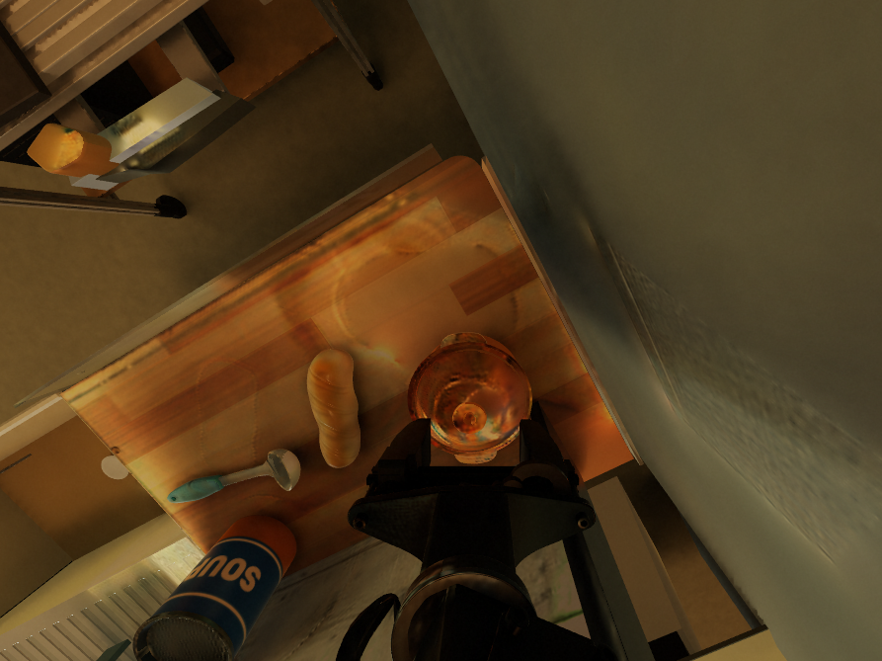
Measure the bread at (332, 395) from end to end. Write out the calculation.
Physical size ≈ 9.5 cm
Edges: (327, 348), (340, 467)
Size in pixels = sqrt((340 - 327)^2 + (467 - 348)^2) = 120 px
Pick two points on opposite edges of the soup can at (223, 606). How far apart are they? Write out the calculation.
Physical size ≈ 6.3 cm
Edges: (189, 574), (250, 630)
Size in pixels = sqrt((250 - 189)^2 + (630 - 574)^2) = 83 px
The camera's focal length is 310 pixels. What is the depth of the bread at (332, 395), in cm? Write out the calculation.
Distance from the camera = focal length * physical size / size in pixels = 310 * 9.5 / 120 = 24.5 cm
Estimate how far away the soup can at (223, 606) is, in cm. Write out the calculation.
Distance from the camera = focal length * physical size / size in pixels = 310 * 6.3 / 83 = 23.5 cm
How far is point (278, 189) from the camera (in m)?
0.740
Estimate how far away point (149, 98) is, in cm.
53.1
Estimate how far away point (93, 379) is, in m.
0.260
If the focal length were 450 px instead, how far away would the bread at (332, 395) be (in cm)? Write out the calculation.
Distance from the camera = focal length * physical size / size in pixels = 450 * 9.5 / 120 = 35.6 cm
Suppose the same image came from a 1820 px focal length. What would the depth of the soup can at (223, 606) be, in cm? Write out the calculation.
Distance from the camera = focal length * physical size / size in pixels = 1820 * 6.3 / 83 = 138.1 cm
